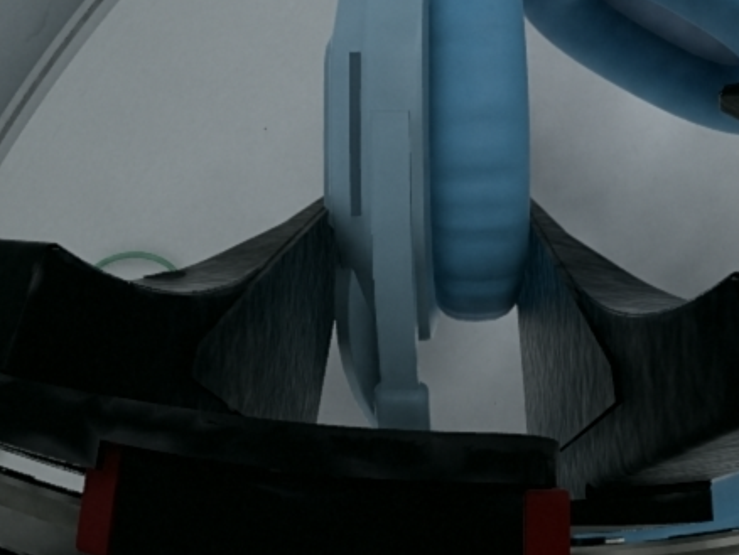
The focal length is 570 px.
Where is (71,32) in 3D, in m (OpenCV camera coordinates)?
(-0.238, -0.180, 0.376)

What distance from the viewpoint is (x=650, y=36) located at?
15.9cm

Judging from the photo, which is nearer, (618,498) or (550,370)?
(618,498)

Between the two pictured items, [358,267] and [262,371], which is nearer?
[262,371]

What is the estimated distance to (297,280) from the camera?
111 millimetres

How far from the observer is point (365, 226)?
11.3 cm

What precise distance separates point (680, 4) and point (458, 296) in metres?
0.090

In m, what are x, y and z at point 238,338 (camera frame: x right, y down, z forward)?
(-0.019, 0.009, 0.083)

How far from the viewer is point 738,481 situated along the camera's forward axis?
0.464 ft

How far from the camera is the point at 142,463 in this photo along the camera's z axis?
3.5 centimetres

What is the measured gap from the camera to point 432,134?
0.110 meters

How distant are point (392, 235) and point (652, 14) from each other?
0.118 m

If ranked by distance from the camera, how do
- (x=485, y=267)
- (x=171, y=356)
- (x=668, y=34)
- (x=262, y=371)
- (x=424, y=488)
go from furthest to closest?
(x=668, y=34)
(x=485, y=267)
(x=262, y=371)
(x=171, y=356)
(x=424, y=488)

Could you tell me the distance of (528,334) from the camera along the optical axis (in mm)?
122

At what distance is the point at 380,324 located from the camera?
0.379ft

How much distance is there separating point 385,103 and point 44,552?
0.095m

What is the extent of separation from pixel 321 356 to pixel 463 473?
0.106m

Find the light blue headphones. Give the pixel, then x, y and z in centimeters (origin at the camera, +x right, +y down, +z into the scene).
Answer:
(402, 107), at (0.6, -3.3, 10.7)
